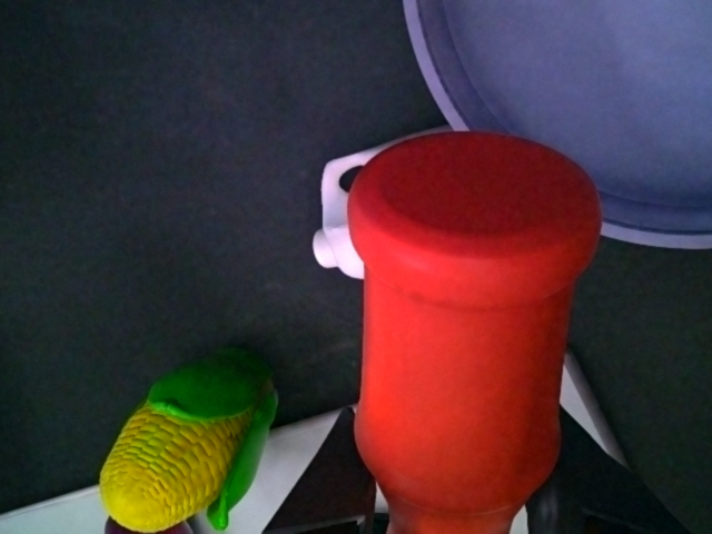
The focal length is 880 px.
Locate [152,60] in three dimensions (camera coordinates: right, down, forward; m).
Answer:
(-0.067, -0.068, 0.290)

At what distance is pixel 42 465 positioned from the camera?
393 mm

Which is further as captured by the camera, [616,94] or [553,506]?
[616,94]

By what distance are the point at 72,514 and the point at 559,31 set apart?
29.4 cm

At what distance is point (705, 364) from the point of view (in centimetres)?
25.9

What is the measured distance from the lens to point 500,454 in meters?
0.111

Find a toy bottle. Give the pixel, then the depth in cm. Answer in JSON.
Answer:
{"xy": [435, 257], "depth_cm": 9.3}

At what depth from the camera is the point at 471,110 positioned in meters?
0.208

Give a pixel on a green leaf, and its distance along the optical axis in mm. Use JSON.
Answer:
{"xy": [231, 395], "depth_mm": 291}

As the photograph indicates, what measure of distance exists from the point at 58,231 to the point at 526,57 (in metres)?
0.196

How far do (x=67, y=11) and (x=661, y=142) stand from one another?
7.74 inches

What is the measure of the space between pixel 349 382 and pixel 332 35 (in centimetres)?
12.0

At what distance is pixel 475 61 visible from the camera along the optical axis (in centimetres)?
22.2

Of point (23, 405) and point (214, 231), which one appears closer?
point (214, 231)

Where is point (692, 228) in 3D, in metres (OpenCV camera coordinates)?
(0.075, -0.009, 0.198)

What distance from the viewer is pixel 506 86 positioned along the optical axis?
0.739ft

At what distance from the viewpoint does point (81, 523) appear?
38.9 centimetres

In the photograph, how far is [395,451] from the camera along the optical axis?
11.5cm

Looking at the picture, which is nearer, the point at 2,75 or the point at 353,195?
the point at 353,195
